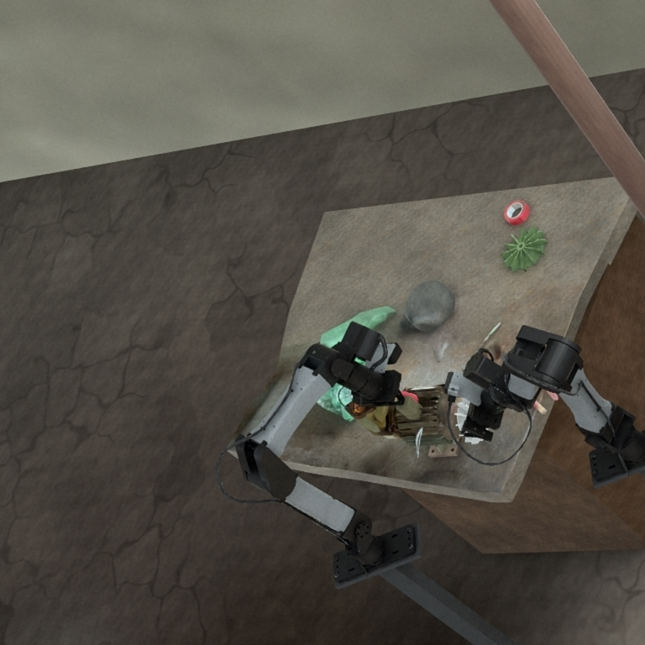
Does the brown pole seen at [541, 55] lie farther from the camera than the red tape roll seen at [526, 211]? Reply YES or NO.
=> NO
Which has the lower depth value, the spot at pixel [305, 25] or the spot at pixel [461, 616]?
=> The spot at pixel [461, 616] is closer.
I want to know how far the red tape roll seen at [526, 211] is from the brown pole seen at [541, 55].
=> I'd say 1.31 m.
